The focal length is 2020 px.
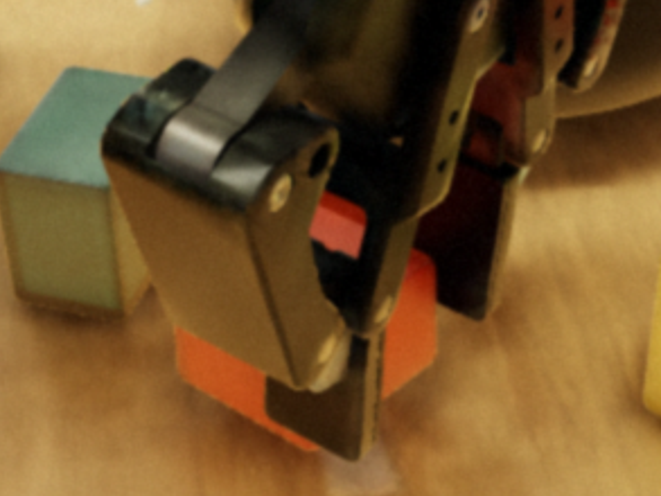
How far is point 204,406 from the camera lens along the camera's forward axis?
41.7 centimetres

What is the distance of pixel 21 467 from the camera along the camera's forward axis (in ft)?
1.330

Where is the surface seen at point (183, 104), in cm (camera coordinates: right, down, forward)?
(-2.1, -2.1, 29.0)

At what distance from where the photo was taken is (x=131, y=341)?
0.434 metres

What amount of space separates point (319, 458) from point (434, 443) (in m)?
0.023

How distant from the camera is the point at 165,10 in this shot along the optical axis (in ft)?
1.758

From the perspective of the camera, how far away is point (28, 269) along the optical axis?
43.6 centimetres

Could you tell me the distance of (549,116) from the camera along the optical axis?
37.3cm

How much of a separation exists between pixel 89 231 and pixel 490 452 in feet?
0.313

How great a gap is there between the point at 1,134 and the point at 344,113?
0.643 ft

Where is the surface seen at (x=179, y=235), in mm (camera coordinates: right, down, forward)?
(-22, -2, 298)

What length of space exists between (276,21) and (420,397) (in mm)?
140

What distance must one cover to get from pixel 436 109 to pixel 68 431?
0.134 metres

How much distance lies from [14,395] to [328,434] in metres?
0.082

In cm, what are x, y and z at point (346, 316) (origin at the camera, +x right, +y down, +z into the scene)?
(0.3, 1.2, 33.9)

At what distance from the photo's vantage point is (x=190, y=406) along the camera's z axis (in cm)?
41.7

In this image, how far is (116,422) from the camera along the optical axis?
414mm

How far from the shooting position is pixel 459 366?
1.393ft
